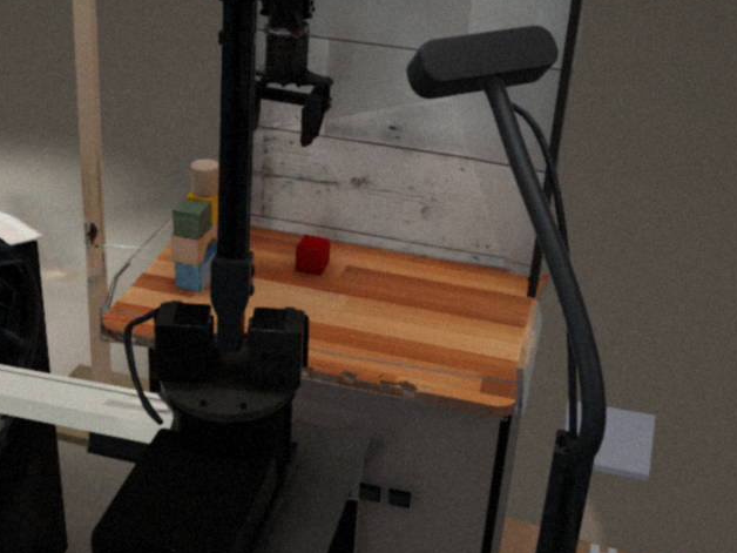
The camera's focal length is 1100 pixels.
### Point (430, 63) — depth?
It's about 0.624 m away.

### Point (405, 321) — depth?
Around 1.080 m.

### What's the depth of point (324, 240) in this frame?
That's 1.153 m.

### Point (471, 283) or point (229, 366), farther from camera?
It's point (471, 283).

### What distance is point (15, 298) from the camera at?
That's 1.132 m.

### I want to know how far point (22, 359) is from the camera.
Point (22, 359) sits about 1.174 m away.

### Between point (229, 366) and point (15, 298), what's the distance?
It comes to 0.424 m.

